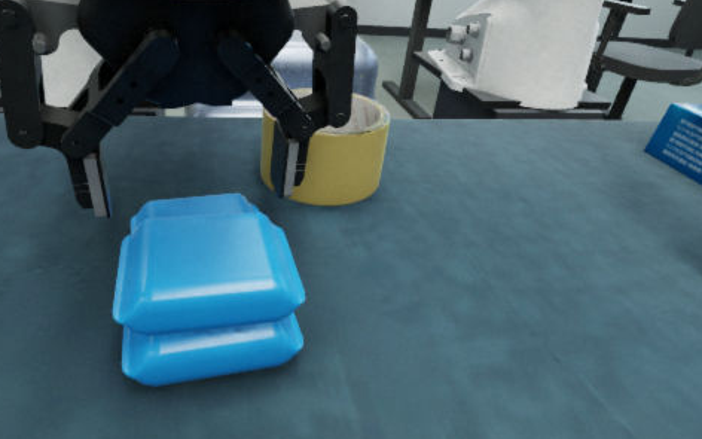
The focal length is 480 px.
[request] So how far away from us is point [0, 26] in this picture (cm)? Just the number.
[reply] 15.4
[request] Which is nearer to us in this shot, point [496, 435] or point [213, 182]?
[reply] point [496, 435]
[request] Give the 3D distance separating point [496, 435] and point [631, 325]. Measure in cm. Just the number.
[reply] 11.7
[request] What's the distance from my viewpoint to point [371, 240] (cm)? Just the number.
[reply] 30.3
[request] What distance separates point [192, 17] from the camera (cm)? Just the number.
[reply] 17.8
